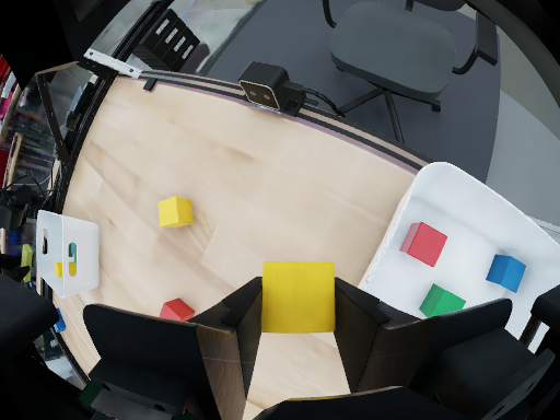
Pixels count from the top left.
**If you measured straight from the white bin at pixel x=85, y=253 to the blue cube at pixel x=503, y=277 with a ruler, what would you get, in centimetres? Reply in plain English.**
They're about 56.1 centimeters apart.

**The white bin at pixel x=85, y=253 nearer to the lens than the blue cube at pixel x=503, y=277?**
no

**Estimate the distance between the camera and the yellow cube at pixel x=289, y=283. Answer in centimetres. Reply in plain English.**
Approximately 9.0 centimeters.

